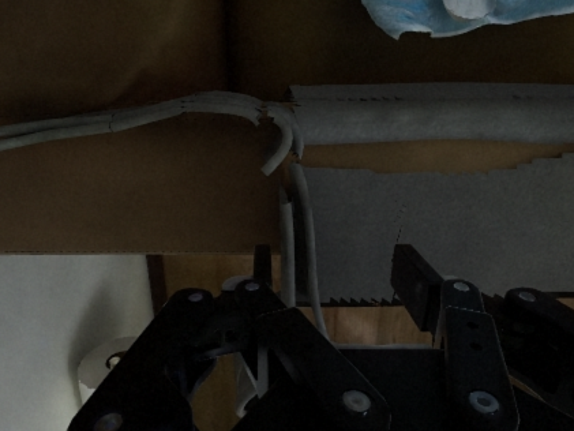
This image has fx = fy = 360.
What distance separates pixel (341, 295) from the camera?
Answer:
253 millimeters
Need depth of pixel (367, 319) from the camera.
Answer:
1112 millimeters
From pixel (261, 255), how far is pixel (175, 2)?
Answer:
249 millimeters
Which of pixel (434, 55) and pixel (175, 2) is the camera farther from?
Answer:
pixel (434, 55)
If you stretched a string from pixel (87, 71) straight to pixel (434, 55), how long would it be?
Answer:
402 millimeters
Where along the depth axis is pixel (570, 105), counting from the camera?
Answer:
237 millimeters
